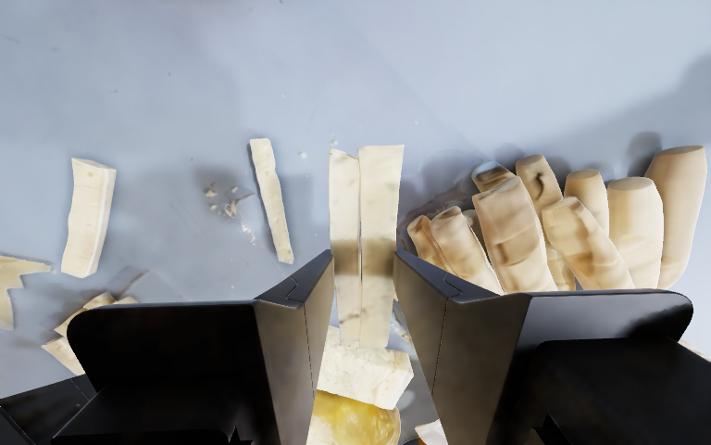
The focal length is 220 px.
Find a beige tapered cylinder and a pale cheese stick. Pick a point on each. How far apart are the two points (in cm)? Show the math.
Beige tapered cylinder: at (579, 230), depth ~ 16.1 cm
Pale cheese stick: at (341, 244), depth ~ 9.5 cm
Gap in the image plane ~ 17.1 cm
Depth gap = 16.1 - 9.5 = 6.6 cm
Straight-line distance = sqrt(gap in the image plane**2 + depth gap**2) = sqrt(17.1**2 + 6.6**2) = 18.3 cm
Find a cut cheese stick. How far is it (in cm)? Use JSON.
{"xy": [382, 172], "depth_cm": 8.6}
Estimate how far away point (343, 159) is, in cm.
8.3
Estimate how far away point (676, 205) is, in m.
0.169
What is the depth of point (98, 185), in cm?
15.6
